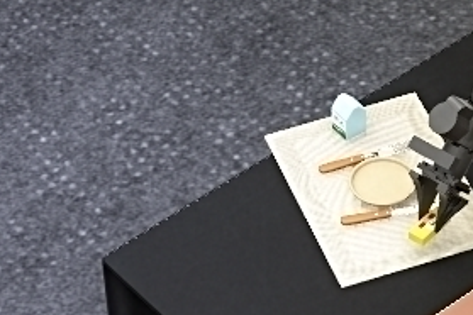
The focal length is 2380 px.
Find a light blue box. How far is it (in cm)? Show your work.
Position in the image: (353, 116)
Endpoints: (349, 96), (349, 138)
Size in pixels = 138 - 96 = 42 px
Actual size ≈ 8.1 cm
Depth = focal length * actual size / size in pixels = 2380 * 8.1 / 42 = 459.0 cm
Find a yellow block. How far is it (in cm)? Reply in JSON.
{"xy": [421, 234], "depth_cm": 420.4}
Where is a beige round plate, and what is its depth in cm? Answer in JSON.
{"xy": [392, 182], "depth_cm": 437.6}
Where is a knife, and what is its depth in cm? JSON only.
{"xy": [383, 214], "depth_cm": 431.4}
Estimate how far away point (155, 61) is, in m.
5.78
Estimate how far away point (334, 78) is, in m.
5.68
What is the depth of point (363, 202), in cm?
434.3
